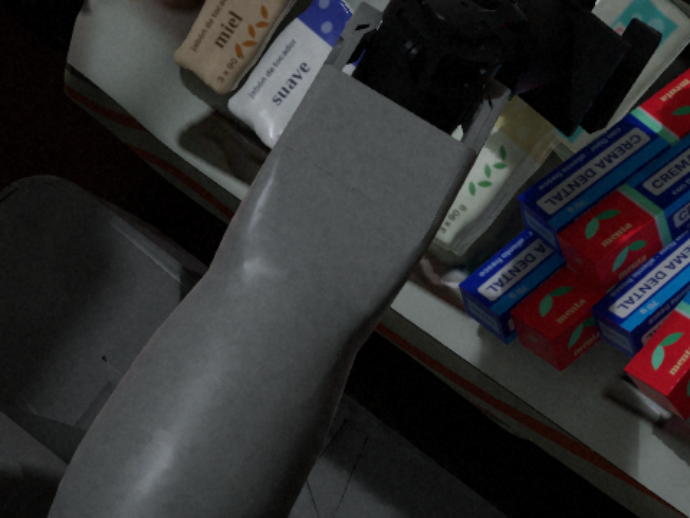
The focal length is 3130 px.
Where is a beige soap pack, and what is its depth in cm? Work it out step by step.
Location: (222, 35)
Endpoints: (201, 10), (262, 50)
Size in pixels = sqrt((262 - 201)^2 + (50 - 10)^2) = 73 px
True size ≈ 4.5 cm
Distance = focal length * true size / size in pixels = 3130 * 4.5 / 73 = 192.9 cm
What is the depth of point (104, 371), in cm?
227.0
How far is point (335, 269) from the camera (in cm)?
153.6
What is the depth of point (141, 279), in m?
2.274
